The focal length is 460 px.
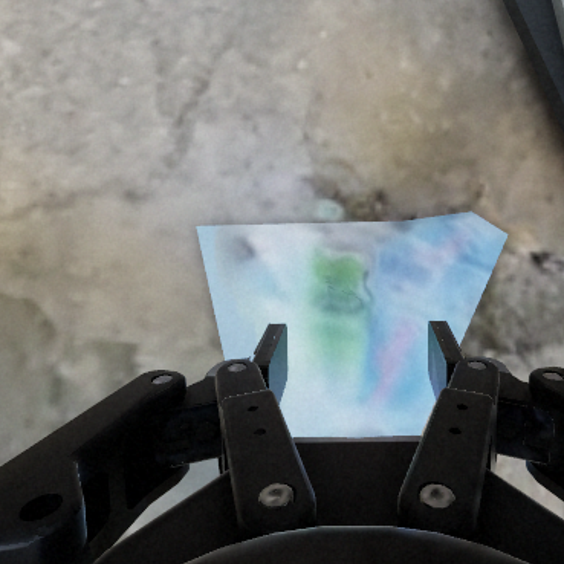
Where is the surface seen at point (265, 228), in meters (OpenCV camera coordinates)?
(-0.006, -0.033, 0.265)

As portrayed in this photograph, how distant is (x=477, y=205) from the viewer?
246 mm

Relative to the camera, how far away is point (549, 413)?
0.364 ft

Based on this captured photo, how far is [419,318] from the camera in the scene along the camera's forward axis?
245mm

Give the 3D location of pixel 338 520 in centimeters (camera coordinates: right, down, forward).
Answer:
(1.1, 3.8, 8.2)

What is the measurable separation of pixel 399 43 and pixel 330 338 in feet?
0.610

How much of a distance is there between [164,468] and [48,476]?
1.53 inches

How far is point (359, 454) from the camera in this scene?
0.098 m

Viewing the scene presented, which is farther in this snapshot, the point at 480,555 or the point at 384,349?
the point at 384,349

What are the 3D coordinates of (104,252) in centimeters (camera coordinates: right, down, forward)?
(-9.7, -2.1, 28.6)

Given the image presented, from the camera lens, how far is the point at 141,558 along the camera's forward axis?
0.080 meters

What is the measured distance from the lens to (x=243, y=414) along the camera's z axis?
0.103 metres

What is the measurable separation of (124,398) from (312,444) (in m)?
0.048

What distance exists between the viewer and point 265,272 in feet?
0.863

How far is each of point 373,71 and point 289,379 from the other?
0.621ft

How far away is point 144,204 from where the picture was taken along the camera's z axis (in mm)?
283

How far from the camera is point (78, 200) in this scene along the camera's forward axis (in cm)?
29.1

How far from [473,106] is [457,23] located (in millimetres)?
58

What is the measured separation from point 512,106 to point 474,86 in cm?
2.6
